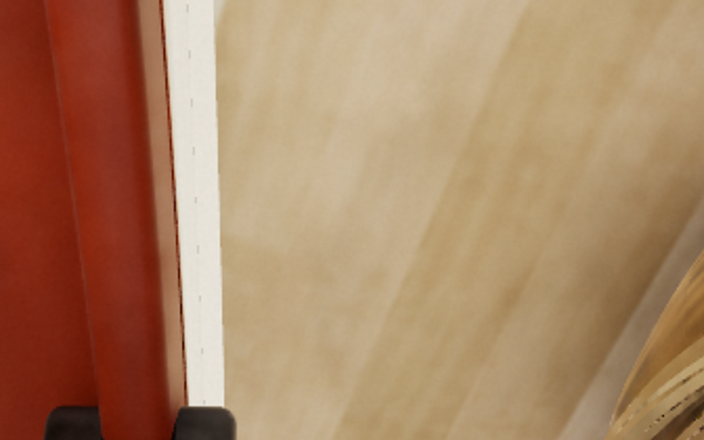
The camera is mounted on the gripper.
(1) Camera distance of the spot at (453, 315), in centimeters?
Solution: Approx. 26.4 cm
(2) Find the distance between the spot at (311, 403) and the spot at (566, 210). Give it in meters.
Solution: Approx. 0.073 m
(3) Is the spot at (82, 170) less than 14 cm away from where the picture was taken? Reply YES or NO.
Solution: YES
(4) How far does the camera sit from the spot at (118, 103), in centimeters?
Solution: Approx. 9.9 cm
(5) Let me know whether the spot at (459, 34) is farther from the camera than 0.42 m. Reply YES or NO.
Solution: NO
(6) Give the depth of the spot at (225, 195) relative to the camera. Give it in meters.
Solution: Approx. 0.242 m
